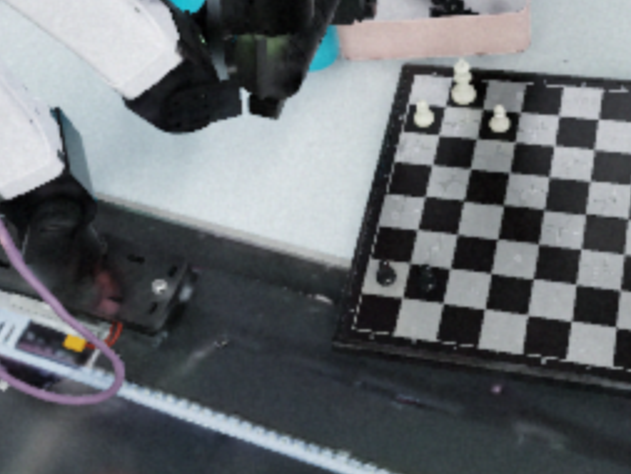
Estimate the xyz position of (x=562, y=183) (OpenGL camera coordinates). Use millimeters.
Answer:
(197, 43, -917)

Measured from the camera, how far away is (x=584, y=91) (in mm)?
965

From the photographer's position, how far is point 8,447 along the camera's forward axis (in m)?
0.881

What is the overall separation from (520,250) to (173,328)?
282 millimetres

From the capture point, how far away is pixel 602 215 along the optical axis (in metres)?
0.895

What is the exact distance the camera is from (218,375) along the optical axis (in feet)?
2.906

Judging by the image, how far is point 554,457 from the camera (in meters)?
0.811

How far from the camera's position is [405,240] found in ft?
2.986

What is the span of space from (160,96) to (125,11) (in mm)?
74

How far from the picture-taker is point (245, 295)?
3.023ft

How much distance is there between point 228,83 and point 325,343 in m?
0.230

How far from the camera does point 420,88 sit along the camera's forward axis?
39.12 inches

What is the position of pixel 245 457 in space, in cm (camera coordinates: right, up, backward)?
(-5.2, -16.4, -84.8)

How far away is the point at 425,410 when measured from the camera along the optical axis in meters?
0.845

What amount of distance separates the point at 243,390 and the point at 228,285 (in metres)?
0.096

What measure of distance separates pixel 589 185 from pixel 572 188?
0.54 inches

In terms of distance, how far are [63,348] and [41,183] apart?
0.179 metres

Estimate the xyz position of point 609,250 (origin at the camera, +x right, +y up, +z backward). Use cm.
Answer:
(22.4, -1.0, -87.7)
